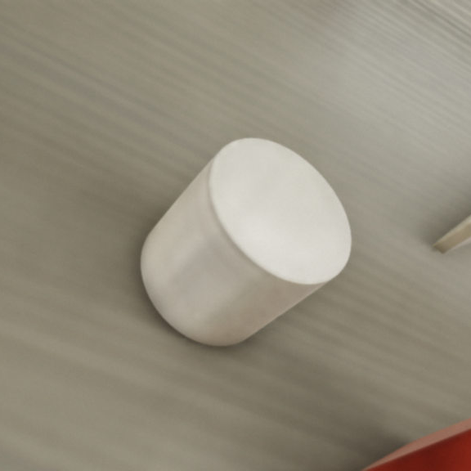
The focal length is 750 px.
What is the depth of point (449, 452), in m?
0.123
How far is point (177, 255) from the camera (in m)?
0.135
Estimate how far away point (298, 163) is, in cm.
13.9
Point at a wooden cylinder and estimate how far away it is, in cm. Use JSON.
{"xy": [230, 224], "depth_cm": 12.4}
